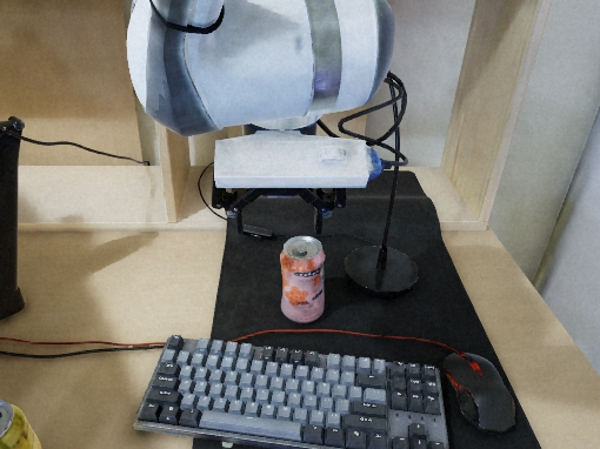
Input: If you measured from the camera, would the pink soda can at (310, 255) or the black desk lamp at (394, 273) be closer?
1: the black desk lamp
2: the pink soda can
Output: 2
Input: Which of the black computer mouse at (482, 383) and the spot at pixel (520, 348) is the camera farther from?
1: the black computer mouse at (482, 383)
2: the spot at pixel (520, 348)
Output: 2
Input: Tell me whether the spot at pixel (364, 112) is closer to the camera than the spot at pixel (302, 85).
1: Yes
2: No
Output: 2
Input: Compute the depth of the spot at pixel (226, 434) in camera coordinates.
1: 251 cm
2: 56 cm
3: 119 cm
Output: 2
Input: Given the spot at pixel (371, 1) and the spot at pixel (388, 119), return the one closer to the camera.
1: the spot at pixel (388, 119)
2: the spot at pixel (371, 1)
Output: 2
